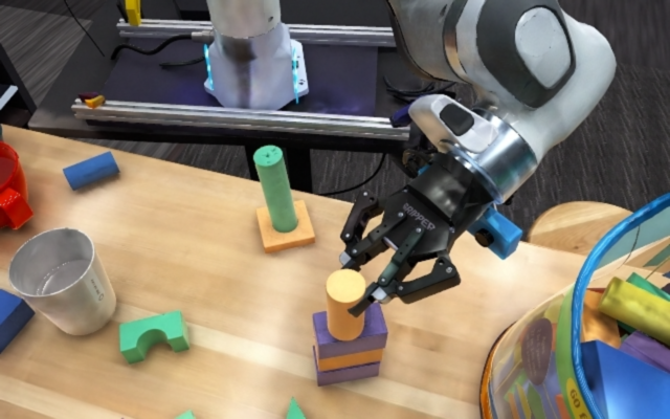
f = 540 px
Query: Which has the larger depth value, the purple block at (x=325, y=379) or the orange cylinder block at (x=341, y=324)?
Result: the purple block
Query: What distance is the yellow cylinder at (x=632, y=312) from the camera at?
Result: 50.5 centimeters
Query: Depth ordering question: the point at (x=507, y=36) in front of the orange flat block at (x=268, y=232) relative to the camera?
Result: yes
